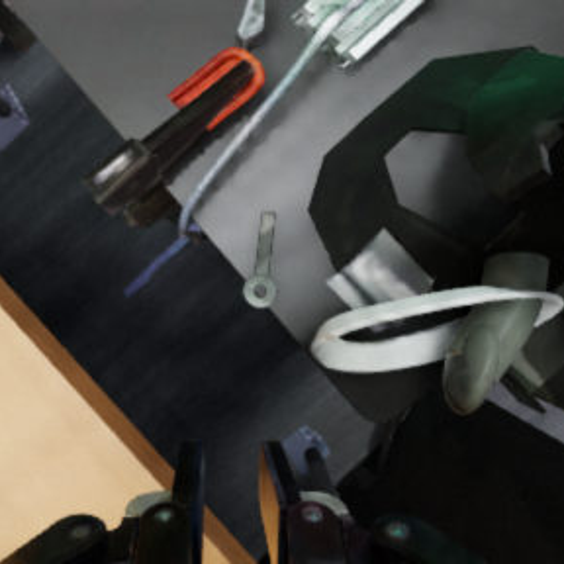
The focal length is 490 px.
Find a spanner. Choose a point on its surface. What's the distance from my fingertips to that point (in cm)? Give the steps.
Where the fingertips would meet: pixel (230, 468), depth ≈ 16.0 cm
Spanner: pixel (257, 302), depth ≈ 27.1 cm
Forward = object depth - fingertip depth = 27.1 - 16.0 = 11.1 cm
Right of the fingertips ≈ 1.8 cm
Down from the fingertips ≈ -5.0 cm
Total distance = sqrt(forward^2 + right^2 + down^2) = sqrt(11.1^2 + 1.8^2 + (-5.0)^2) = 12.3 cm
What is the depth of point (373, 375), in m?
0.272
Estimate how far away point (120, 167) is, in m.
0.229
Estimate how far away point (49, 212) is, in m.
1.138
